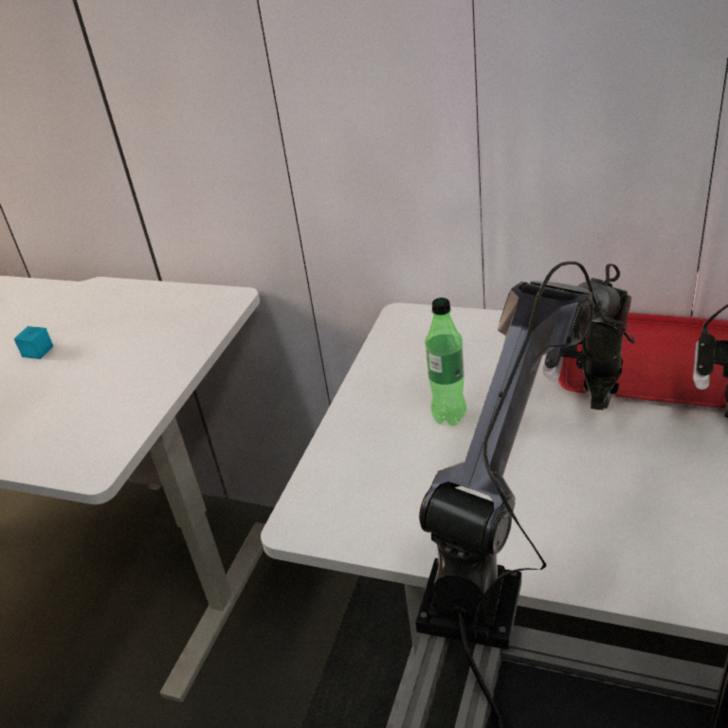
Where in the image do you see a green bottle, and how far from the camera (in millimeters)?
(444, 347), 1305 millimeters

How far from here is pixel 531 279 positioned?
1.620 meters

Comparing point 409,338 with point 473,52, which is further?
point 409,338

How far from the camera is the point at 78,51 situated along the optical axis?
1.646 metres

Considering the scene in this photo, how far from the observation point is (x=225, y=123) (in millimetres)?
1633

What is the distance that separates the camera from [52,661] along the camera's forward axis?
2.009 meters

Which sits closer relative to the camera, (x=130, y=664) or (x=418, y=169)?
(x=418, y=169)

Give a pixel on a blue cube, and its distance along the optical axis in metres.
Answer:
[29, 340], 1.692 metres

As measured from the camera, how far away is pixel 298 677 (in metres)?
1.893

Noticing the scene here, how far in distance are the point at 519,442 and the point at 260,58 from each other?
2.819ft

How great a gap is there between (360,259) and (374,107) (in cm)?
33.3

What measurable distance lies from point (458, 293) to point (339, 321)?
0.296m

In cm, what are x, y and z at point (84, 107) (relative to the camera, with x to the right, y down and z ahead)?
(-59.5, -54.6, 172.2)

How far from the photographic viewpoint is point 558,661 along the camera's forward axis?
968 mm

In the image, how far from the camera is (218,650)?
1.977 meters

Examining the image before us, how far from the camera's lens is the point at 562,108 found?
1403mm

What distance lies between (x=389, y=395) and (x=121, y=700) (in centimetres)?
103.6

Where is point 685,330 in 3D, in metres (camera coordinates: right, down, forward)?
(0.616, -0.064, 1.547)

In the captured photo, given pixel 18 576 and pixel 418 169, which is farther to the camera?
pixel 18 576
